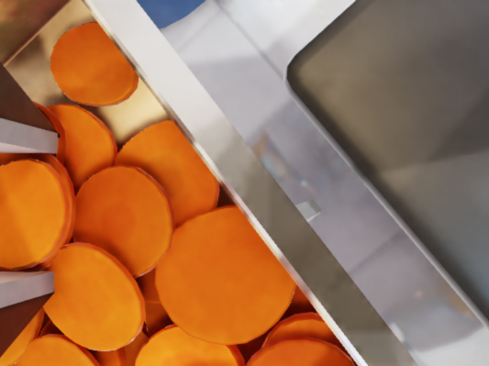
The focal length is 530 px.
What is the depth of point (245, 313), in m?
0.15
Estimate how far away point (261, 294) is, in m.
0.15
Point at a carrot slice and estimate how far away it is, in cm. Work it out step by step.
Location: (10, 227)
Opposite edges: (26, 158), (26, 268)
Span in the image = 268 − 158 = 110 px
Physical span ≈ 3.1 cm
Distance = focal length × physical span ÷ span in the image = 530 × 3.1 ÷ 110 = 14.9 cm
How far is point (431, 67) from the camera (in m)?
0.75
